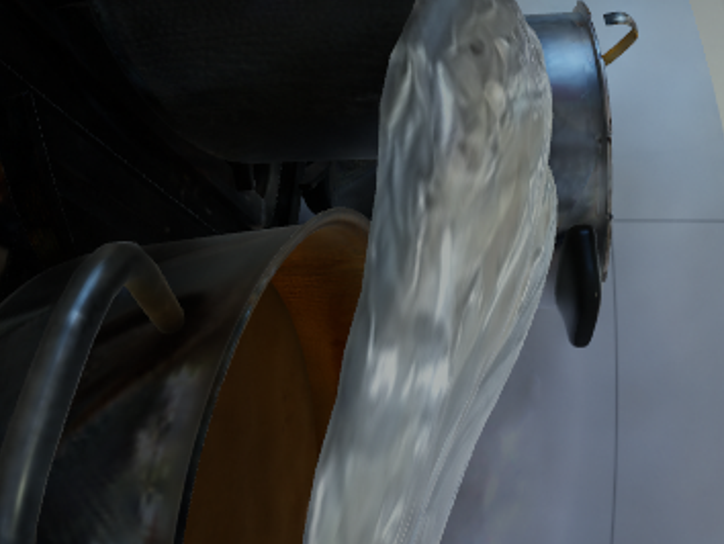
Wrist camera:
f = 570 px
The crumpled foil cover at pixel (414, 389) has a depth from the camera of 93mm.
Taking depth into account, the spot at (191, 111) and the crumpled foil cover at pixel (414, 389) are 201mm apart.
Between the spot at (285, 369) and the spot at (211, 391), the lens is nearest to the spot at (211, 391).
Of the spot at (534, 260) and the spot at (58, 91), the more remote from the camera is the spot at (534, 260).
